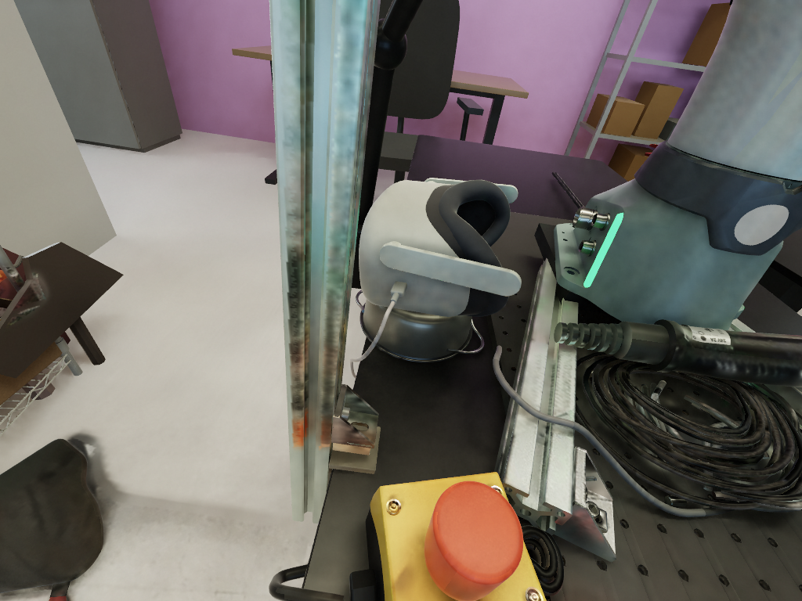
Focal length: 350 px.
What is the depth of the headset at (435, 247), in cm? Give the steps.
Real size ≈ 10.1 cm
Endpoints: (359, 247), (491, 247)
Apparent size = 491 − 359 = 132 px
Depth = focal length × real size ÷ apparent size = 350 × 10.1 ÷ 132 = 26.8 cm
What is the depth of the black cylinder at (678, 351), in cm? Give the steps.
Real size ≈ 3.9 cm
Endpoints: (676, 370), (682, 324)
Apparent size = √((682 − 676)² + (370 − 324)²) = 46 px
Depth = focal length × real size ÷ apparent size = 350 × 3.9 ÷ 46 = 29.7 cm
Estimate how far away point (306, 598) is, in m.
0.181
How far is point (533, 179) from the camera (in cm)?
86.2
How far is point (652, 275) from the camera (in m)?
0.303
